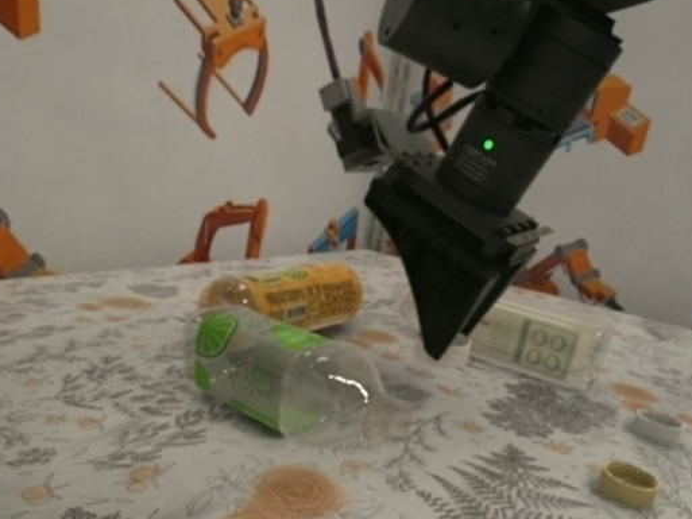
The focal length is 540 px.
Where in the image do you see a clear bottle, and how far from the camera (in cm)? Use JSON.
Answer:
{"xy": [263, 360], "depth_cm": 31.1}

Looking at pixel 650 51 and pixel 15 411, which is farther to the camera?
pixel 650 51

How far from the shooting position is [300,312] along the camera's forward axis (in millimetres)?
474

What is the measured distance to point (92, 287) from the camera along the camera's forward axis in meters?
0.577

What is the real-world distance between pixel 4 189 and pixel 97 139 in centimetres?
12.3

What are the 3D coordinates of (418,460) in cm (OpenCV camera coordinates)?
(4.4, 12.4, 31.4)

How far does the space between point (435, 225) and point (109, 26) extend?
49.9 centimetres

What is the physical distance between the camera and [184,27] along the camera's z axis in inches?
28.94

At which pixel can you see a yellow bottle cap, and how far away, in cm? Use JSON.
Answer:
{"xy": [633, 490], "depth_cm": 29.3}

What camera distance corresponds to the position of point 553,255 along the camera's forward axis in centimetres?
98.6

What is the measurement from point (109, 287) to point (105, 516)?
1.322 ft

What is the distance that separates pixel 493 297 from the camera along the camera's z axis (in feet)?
1.296

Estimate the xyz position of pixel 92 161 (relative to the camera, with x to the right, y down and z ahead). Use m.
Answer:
(-0.303, -0.108, 0.658)

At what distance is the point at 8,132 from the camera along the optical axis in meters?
0.579

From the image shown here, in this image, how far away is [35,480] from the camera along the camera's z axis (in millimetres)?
240

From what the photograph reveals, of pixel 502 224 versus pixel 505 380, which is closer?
pixel 502 224

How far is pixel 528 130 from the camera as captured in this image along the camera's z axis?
1.086ft

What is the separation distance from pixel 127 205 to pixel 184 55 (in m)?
0.204
